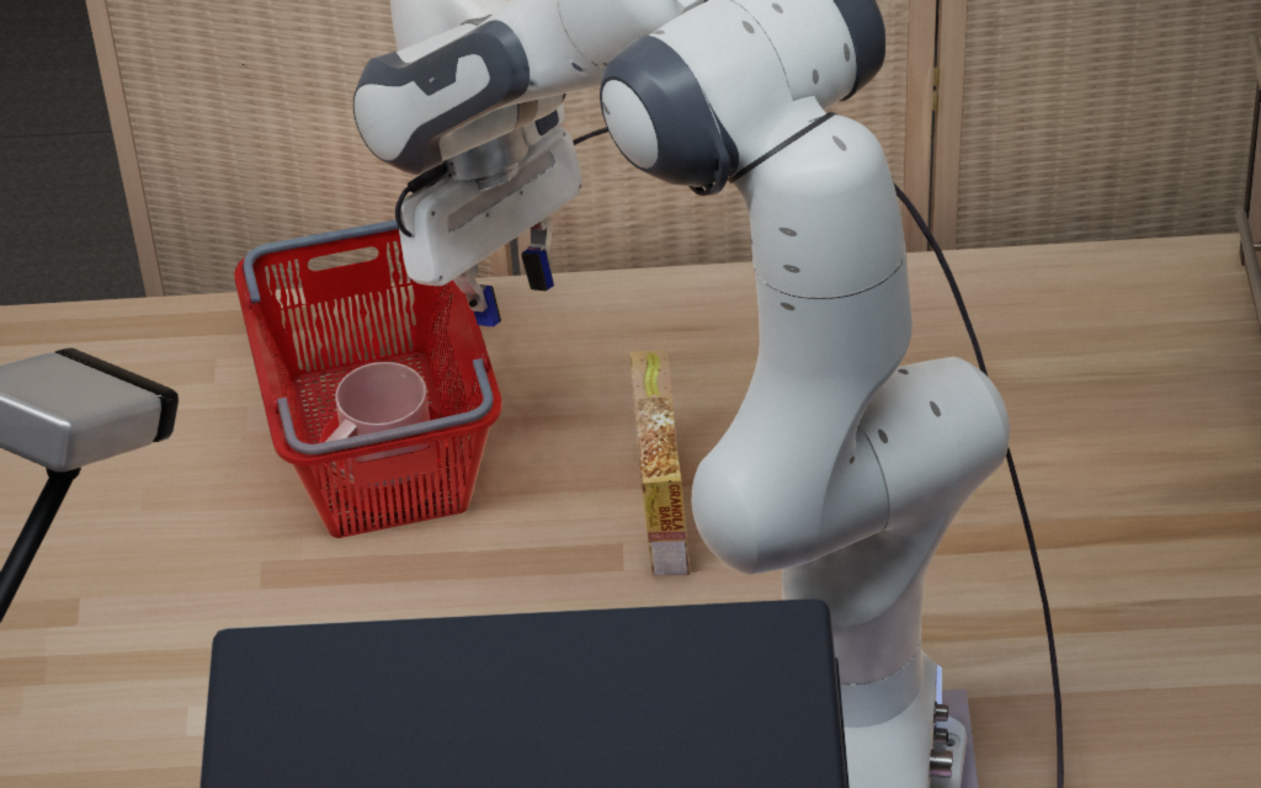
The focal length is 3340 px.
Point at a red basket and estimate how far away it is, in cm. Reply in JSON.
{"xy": [285, 369], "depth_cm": 311.5}
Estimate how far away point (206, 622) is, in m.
2.94
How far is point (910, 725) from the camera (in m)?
2.65
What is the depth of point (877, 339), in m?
2.40
